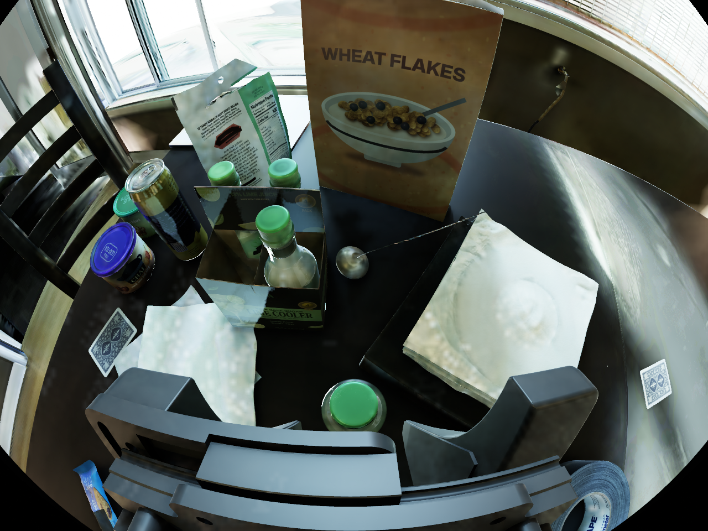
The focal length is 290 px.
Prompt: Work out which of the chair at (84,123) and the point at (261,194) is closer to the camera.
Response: The point at (261,194)

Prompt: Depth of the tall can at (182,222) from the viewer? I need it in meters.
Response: Approximately 0.320 m

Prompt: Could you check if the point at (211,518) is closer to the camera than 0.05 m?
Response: Yes

